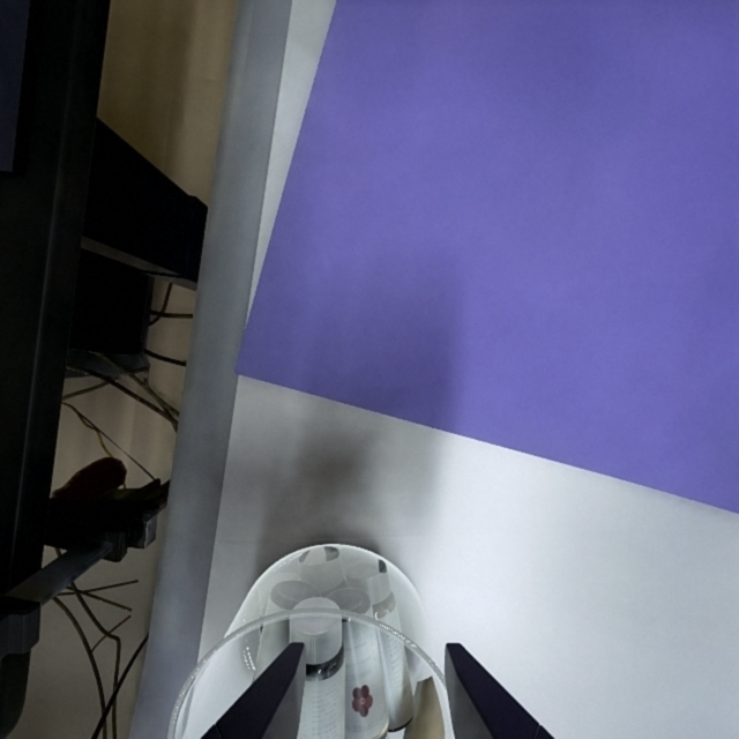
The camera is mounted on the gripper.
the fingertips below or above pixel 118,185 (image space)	Below.
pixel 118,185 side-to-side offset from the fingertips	20 centimeters to the left.
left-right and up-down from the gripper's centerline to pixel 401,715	1 centimeter to the right, then 11 centimeters down.
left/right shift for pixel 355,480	1 centimeter to the left.
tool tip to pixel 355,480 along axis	12 centimeters.
